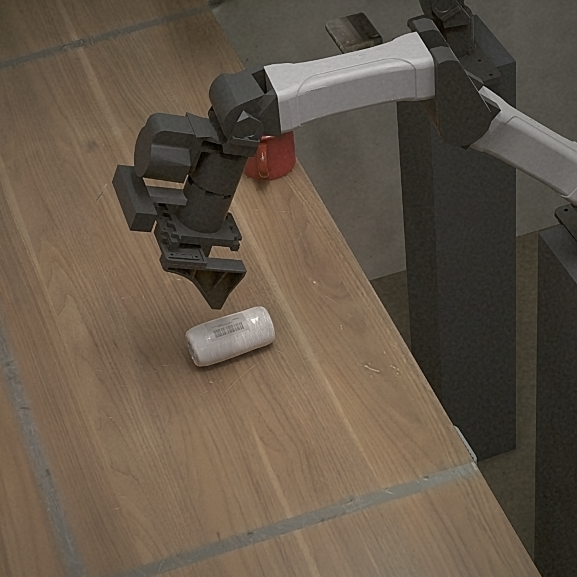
<question>What distance is the whitish cylinder at column 233, row 344 from the camera at?</question>
<answer>Roughly 7 ft.</answer>
<question>Before I pick it up, is the whitish cylinder at column 233, row 344 wider than 0.089 ft?</question>
<answer>yes</answer>
